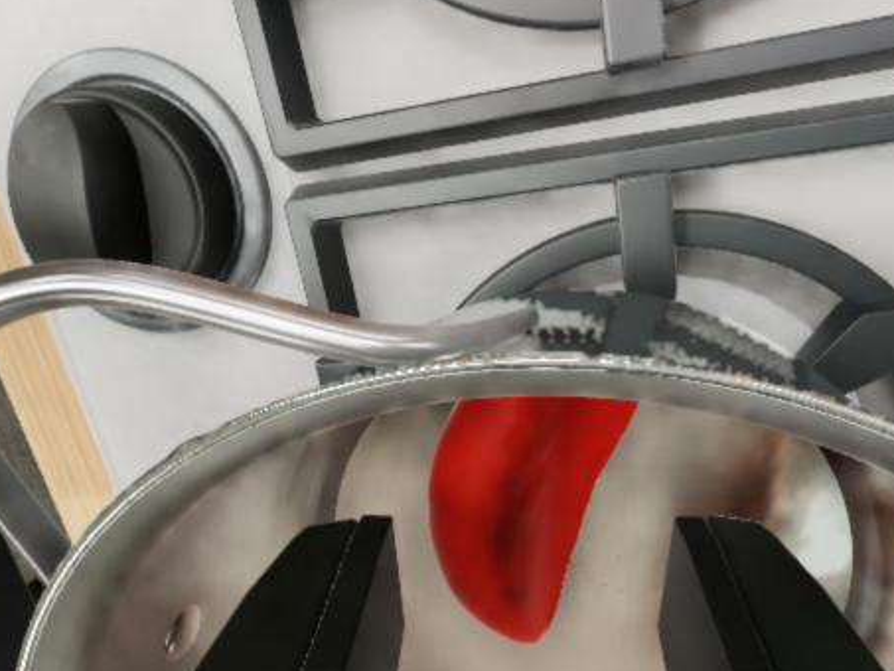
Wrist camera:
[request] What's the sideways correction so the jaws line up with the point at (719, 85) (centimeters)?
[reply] right by 3.2
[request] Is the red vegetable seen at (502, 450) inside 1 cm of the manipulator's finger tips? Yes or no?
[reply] No
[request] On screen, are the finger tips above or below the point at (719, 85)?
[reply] Below
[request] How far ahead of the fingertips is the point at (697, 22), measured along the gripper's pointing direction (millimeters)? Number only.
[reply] 58
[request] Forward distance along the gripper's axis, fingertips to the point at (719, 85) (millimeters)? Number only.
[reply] 48
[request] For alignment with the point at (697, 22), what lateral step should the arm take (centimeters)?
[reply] right by 3.0
